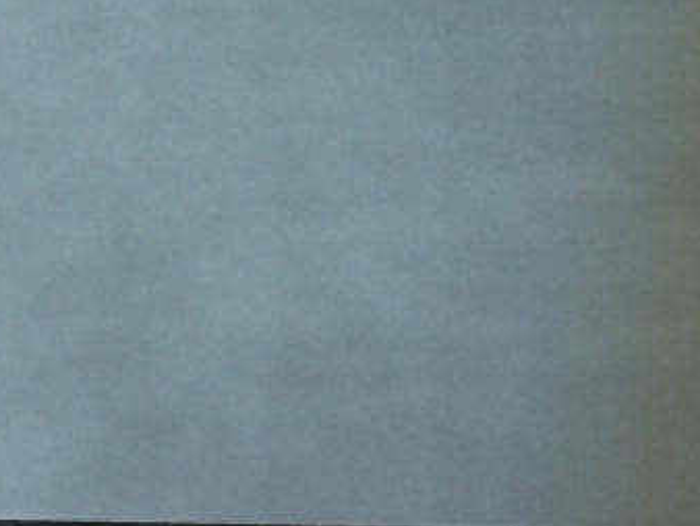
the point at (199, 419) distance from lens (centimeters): 8.5
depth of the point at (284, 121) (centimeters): 7.7
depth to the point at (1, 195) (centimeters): 7.9
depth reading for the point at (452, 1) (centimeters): 7.4
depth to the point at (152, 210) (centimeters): 7.9
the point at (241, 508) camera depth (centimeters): 8.8
